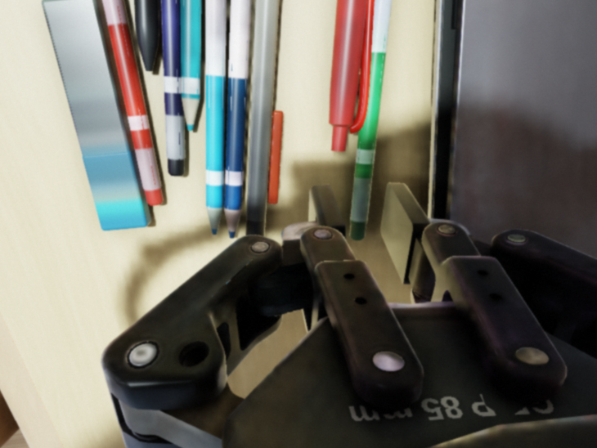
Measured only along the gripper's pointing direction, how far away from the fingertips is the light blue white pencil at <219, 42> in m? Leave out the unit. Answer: 0.020
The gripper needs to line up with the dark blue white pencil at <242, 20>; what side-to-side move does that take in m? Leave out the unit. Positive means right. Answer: -0.041
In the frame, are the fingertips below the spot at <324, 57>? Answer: Yes.
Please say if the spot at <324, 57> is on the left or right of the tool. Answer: left
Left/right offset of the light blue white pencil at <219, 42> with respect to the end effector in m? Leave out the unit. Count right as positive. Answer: -0.050
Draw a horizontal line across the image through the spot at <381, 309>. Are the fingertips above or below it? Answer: Above.
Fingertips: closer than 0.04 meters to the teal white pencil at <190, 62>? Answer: No.
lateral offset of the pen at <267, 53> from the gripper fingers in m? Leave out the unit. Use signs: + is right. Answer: -0.033
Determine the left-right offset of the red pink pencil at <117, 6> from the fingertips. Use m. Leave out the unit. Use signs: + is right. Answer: -0.084
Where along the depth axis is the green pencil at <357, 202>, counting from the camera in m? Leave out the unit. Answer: 0.180
